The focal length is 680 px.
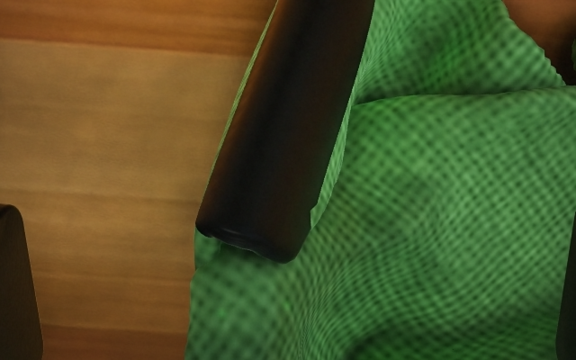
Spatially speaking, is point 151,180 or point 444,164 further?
point 151,180

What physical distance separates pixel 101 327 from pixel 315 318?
0.215ft

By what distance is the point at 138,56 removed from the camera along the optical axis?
0.405 feet

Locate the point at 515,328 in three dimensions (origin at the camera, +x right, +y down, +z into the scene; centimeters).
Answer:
(3.7, 2.5, 11.2)

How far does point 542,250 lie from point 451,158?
2.5cm

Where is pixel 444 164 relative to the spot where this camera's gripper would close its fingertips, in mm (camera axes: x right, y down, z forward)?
(23, -11, 20)

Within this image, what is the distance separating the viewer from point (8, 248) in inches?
2.90

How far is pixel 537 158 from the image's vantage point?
4.28 inches

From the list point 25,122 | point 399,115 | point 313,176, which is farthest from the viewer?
point 25,122

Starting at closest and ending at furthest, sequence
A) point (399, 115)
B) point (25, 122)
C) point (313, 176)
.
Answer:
1. point (313, 176)
2. point (399, 115)
3. point (25, 122)

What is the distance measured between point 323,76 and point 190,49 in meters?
0.040

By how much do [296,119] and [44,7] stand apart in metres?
0.061

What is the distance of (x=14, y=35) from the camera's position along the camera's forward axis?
12.2 cm

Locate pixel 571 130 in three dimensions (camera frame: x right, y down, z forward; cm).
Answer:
(4.5, -0.8, 10.9)

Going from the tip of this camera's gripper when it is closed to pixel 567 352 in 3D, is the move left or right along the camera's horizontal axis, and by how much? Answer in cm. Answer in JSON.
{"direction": "right", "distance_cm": 3.1}

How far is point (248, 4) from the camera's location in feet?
0.393

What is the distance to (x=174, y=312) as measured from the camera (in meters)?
0.143

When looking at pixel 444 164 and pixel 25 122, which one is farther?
pixel 25 122

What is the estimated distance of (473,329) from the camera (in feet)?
0.374

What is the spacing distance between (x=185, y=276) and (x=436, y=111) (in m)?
0.063

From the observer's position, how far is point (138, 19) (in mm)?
121

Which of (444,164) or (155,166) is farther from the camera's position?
(155,166)

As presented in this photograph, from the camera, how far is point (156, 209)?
134mm

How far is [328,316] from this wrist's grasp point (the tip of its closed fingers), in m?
0.022

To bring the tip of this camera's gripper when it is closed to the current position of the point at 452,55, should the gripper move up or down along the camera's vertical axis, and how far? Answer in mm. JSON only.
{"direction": "up", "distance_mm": 29}

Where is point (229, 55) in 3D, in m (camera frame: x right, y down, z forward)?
(-0.010, -0.022, 0.123)
